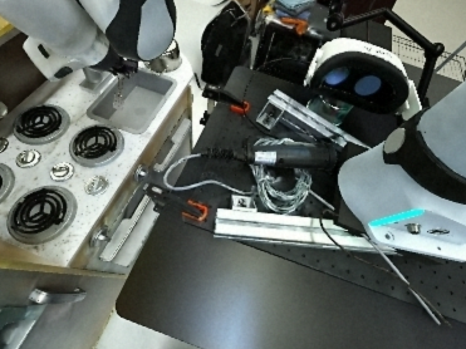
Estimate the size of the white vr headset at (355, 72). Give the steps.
Physical size ≈ 20.6 cm
Opposite edges: (312, 58), (416, 94)
Apparent size = sqrt((416 - 312)^2 + (94 - 58)^2) = 110 px
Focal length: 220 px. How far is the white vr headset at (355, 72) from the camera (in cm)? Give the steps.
Depth = focal length * physical size / apparent size = 220 * 20.6 / 110 = 41.2 cm
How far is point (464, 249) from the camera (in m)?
0.328
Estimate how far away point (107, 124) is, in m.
0.602
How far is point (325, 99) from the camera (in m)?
0.482
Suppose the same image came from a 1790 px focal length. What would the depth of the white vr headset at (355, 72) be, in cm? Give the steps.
Depth = focal length * physical size / apparent size = 1790 * 20.6 / 110 = 335.2 cm
